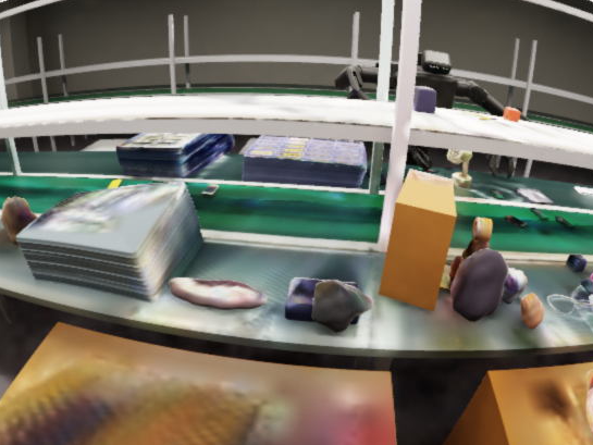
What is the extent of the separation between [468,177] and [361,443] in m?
1.401

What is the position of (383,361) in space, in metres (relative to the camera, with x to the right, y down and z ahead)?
(0.236, 0.378, 0.947)

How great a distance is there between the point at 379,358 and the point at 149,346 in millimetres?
598

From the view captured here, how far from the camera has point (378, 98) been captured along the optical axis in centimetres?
135.6

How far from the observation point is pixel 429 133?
3.300ft

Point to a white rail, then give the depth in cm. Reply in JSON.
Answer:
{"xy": [310, 188], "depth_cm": 157.6}

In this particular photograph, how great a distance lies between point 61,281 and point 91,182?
820mm

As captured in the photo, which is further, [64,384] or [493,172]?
[493,172]

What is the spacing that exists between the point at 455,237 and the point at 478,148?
36.8cm

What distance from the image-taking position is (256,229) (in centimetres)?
127.5

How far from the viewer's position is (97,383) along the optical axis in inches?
28.49

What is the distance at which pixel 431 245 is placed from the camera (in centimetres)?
82.8

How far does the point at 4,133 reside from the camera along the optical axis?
1140 mm

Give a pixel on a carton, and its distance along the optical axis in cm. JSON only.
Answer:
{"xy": [404, 271], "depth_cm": 89.9}

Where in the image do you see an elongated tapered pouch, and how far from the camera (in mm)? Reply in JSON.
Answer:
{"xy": [227, 297], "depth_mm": 913}

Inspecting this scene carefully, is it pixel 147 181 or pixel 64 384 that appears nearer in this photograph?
pixel 64 384

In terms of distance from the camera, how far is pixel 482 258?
848 millimetres

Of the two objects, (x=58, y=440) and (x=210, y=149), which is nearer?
(x=58, y=440)

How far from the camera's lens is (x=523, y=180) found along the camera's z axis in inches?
71.44

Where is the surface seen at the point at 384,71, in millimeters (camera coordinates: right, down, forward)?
(334, -570, 1302)
